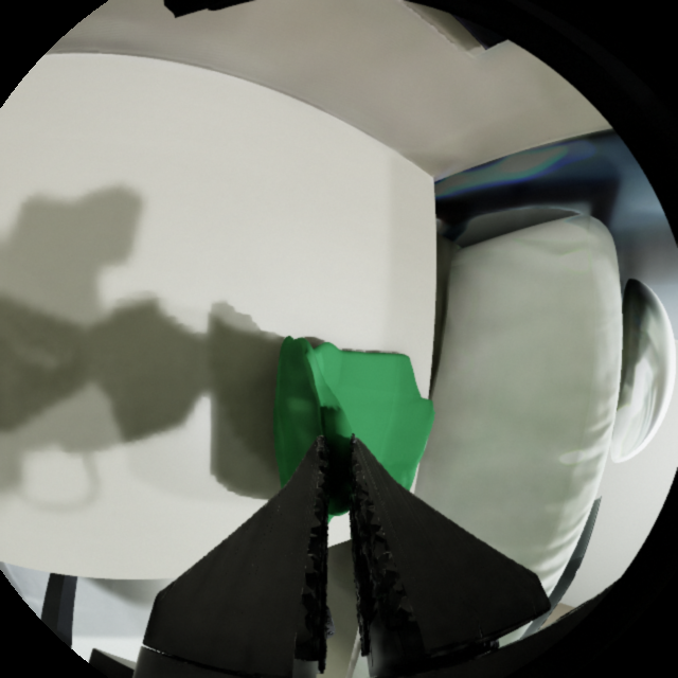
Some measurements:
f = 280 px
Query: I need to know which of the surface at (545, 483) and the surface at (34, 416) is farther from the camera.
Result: The surface at (545, 483)
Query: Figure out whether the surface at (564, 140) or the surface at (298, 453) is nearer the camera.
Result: The surface at (298, 453)
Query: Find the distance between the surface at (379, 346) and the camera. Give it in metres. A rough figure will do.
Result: Approximately 0.23 m
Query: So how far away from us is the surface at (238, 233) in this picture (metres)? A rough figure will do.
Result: Approximately 0.16 m
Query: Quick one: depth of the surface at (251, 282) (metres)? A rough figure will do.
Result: Approximately 0.17 m
